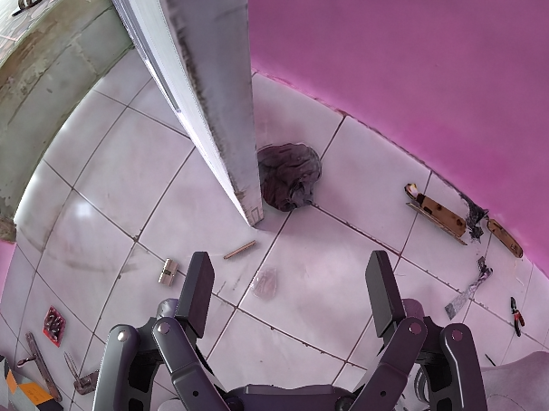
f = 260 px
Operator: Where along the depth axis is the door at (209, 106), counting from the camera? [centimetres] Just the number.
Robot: 13.8
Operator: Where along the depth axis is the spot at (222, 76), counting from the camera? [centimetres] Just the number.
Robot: 12.2
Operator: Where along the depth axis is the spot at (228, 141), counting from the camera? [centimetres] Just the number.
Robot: 19.2
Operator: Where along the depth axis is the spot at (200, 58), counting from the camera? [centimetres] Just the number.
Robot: 10.0
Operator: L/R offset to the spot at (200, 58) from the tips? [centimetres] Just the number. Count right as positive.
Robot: -4.2
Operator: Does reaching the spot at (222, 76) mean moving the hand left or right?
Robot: left
